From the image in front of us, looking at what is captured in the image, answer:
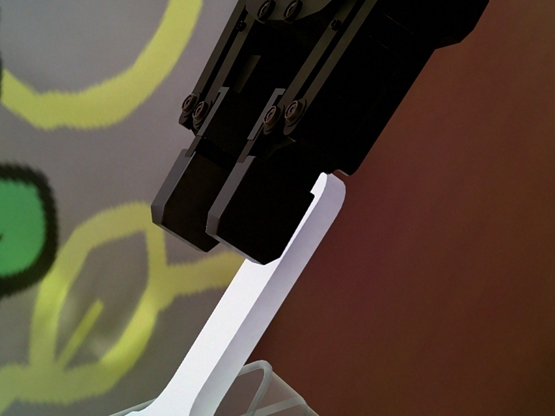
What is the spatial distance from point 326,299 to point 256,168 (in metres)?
0.354

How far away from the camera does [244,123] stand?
0.586m

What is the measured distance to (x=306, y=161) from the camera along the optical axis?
21.43 inches

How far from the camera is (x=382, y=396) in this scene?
0.804 m

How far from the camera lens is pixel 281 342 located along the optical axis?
2.952 feet

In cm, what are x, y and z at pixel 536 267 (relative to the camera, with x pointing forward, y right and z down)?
(78.3, 8.4, 1.9)

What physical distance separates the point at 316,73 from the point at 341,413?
294 mm

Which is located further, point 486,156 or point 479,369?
point 486,156

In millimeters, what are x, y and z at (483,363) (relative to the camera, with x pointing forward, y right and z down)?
(766, 65, 49)

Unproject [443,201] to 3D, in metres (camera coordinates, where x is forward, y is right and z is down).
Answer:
(0.875, 0.060, -0.002)

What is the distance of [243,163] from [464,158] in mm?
348

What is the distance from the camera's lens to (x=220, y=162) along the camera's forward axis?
0.585 m

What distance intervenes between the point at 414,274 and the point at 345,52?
325mm

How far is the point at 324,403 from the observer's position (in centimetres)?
83.5

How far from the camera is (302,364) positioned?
34.30 inches

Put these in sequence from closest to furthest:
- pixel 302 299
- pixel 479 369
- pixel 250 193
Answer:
pixel 250 193 → pixel 479 369 → pixel 302 299

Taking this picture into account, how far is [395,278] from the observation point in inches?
33.91

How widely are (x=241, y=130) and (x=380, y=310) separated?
0.276 m

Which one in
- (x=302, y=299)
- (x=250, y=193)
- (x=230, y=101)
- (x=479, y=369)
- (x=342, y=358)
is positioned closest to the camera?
(x=250, y=193)

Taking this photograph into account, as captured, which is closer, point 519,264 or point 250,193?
point 250,193

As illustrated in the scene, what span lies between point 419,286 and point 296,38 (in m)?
0.273

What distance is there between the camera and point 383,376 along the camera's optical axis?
815 millimetres
